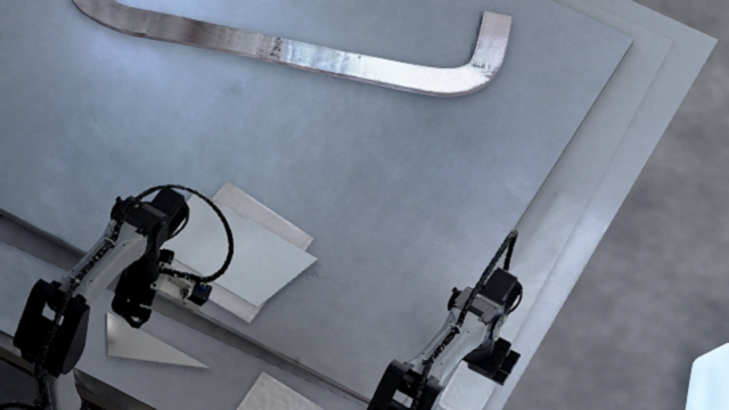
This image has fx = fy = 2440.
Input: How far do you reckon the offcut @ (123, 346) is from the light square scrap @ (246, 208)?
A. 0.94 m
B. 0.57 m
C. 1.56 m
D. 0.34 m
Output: D
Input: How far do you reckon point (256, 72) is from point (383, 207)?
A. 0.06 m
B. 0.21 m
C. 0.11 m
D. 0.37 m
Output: D
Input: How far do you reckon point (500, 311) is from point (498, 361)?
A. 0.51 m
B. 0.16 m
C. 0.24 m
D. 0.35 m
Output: B
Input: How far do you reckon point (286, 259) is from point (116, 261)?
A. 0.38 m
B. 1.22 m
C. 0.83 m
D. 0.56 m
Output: D
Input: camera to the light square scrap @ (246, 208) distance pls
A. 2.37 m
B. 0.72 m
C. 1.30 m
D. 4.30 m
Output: D
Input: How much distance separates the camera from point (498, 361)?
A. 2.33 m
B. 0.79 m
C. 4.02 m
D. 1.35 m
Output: C
